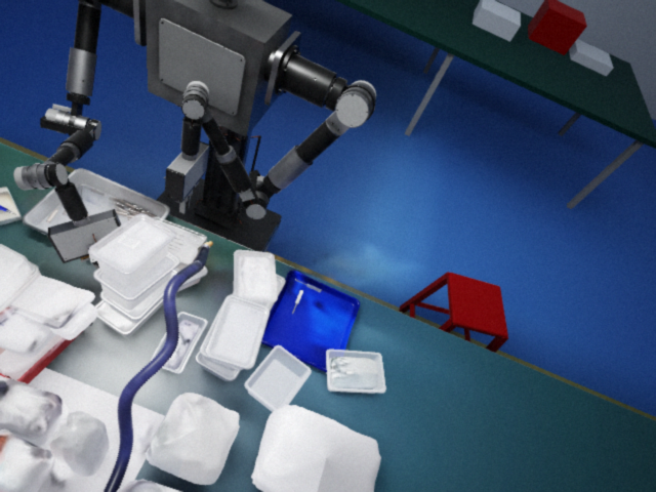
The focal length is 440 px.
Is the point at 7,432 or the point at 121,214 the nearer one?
the point at 7,432

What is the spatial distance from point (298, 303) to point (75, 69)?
90.3cm

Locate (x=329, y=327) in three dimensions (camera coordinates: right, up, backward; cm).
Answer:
(0.5, -24.7, -133.2)

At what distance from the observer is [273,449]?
1012 mm

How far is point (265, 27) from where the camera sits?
1.045 m

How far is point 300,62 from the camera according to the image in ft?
3.582

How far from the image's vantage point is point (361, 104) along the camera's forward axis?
106.8cm

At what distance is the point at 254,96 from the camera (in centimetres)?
111.6

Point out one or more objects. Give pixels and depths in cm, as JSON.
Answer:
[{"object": "dark blue ribbed hose", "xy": [127, 423], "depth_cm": 97.4}, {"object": "empty tray", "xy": [279, 377], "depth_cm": 119.5}, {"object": "white packaging", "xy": [12, 323], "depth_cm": 96.3}]

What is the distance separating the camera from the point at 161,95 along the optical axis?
120.3 centimetres

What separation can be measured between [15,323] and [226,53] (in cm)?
77.3

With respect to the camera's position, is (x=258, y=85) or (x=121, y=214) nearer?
(x=258, y=85)

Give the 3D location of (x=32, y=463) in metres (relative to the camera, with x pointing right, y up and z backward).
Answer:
(-0.554, -0.408, -0.823)

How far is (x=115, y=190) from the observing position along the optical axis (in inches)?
53.63

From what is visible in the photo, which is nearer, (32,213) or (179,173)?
(179,173)

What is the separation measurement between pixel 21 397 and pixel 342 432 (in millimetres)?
702

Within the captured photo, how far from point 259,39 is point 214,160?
30.87 inches

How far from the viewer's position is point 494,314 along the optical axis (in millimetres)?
1947
